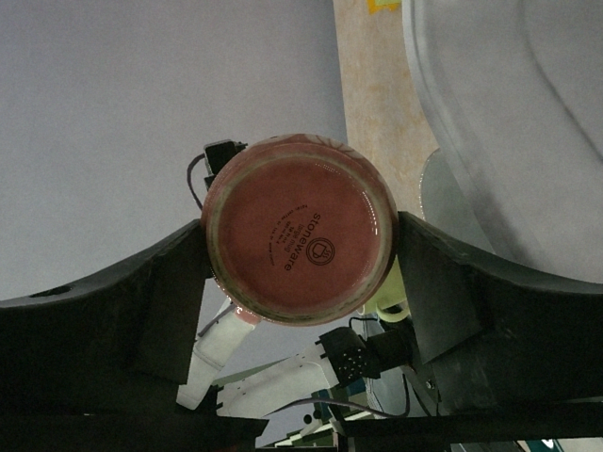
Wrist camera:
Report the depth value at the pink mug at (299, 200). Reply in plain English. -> About 13.5 cm from the camera.
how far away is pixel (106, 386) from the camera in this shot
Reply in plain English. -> Around 7.9 cm.
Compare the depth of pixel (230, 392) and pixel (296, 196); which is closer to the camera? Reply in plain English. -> Pixel (296, 196) is nearer the lens.
